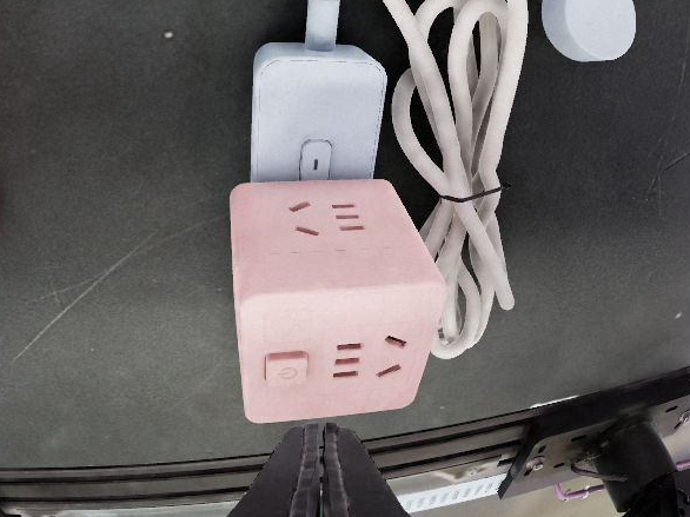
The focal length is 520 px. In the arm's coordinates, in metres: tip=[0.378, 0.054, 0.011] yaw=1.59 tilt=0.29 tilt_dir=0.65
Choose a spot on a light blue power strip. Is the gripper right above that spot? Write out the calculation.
Light blue power strip: pixel (323, 79)
Spot straight below the gripper: (265, 178)
Error right in the image ≈ 0.021 m
Error up in the image ≈ 0.036 m
Image right, in the arm's axes = (cos(yaw), sin(yaw)) = (cos(1.59), sin(1.59)) = (-0.019, 1.000)
Image up, in the arm's axes = (-sin(yaw), cos(yaw)) = (-1.000, -0.019)
Move = error right × image right + error up × image up = 0.021 × (-0.019, 1.000) + 0.036 × (-1.000, -0.019) = (-0.036, 0.020) m
Target = tip + move = (0.378, 0.054) + (-0.036, 0.020) = (0.342, 0.074) m
Distance to move = √((-0.036)² + 0.020²) = 0.041 m
Lined up (within 0.02 m)? 0.041 ≥ 0.02, so no
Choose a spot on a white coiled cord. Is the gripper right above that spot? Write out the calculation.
White coiled cord: pixel (413, 41)
Spot straight below the gripper: (265, 178)
Error right in the image ≈ 0.055 m
Error up in the image ≈ 0.045 m
Image right, in the arm's axes = (cos(yaw), sin(yaw)) = (cos(1.59), sin(1.59)) = (-0.019, 1.000)
Image up, in the arm's axes = (-sin(yaw), cos(yaw)) = (-1.000, -0.019)
Move = error right × image right + error up × image up = 0.055 × (-0.019, 1.000) + 0.045 × (-1.000, -0.019) = (-0.046, 0.054) m
Target = tip + move = (0.378, 0.054) + (-0.046, 0.054) = (0.332, 0.108) m
Distance to move = √((-0.046)² + 0.054²) = 0.071 m
Lined up (within 0.02 m)? 0.071 ≥ 0.02, so no
